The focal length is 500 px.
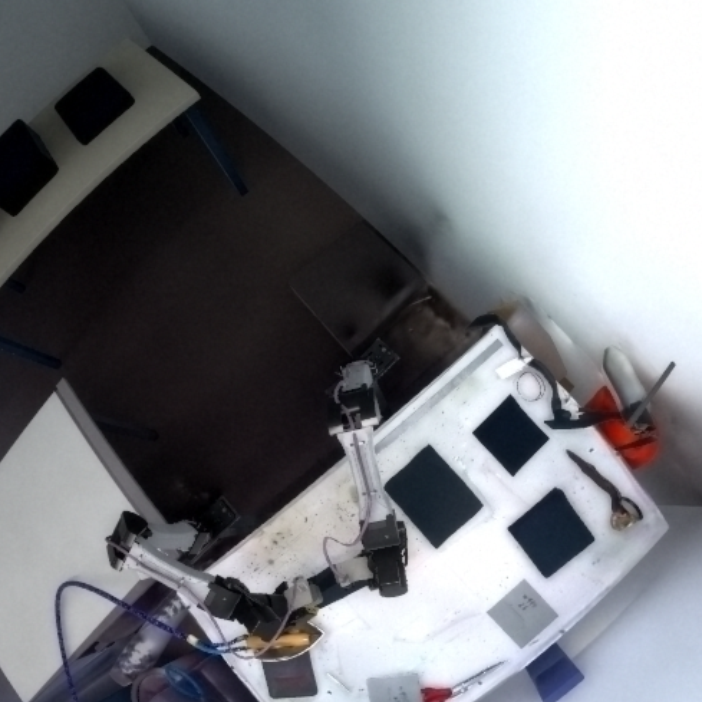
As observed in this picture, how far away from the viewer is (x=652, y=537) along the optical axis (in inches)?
43.45

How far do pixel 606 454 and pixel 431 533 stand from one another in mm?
514

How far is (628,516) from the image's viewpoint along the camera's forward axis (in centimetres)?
111.6

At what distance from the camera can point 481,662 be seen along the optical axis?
1.088 meters

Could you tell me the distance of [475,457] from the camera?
1.243 m

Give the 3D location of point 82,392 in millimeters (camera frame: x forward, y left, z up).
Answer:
(2368, 1415, -198)

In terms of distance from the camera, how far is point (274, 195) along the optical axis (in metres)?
2.488

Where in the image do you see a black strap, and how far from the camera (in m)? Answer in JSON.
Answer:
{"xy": [556, 401], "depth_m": 1.234}

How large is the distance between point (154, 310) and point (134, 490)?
47.56 inches

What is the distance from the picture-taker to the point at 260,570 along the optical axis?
1244mm

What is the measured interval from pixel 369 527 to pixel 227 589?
31.4cm

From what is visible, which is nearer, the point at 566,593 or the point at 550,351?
the point at 566,593

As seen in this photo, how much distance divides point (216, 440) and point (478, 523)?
1363 millimetres

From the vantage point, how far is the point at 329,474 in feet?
4.230

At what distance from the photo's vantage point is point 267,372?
222.8cm

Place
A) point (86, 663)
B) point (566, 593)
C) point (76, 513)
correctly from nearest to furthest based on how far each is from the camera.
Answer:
point (566, 593) → point (76, 513) → point (86, 663)

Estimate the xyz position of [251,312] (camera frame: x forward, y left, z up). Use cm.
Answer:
(232.3, 46.6, 18.6)

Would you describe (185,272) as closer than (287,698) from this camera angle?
No
